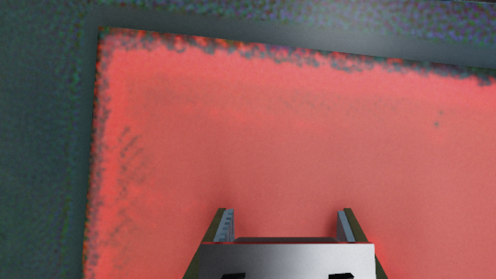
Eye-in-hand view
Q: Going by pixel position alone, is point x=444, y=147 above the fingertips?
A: yes
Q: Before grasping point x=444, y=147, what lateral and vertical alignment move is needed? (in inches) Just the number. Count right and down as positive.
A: [3.1, -1.5]
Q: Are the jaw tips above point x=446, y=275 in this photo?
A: yes
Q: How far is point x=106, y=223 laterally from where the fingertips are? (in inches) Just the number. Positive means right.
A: -3.5
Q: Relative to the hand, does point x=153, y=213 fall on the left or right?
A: left
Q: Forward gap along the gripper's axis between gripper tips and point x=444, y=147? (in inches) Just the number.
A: 0.6
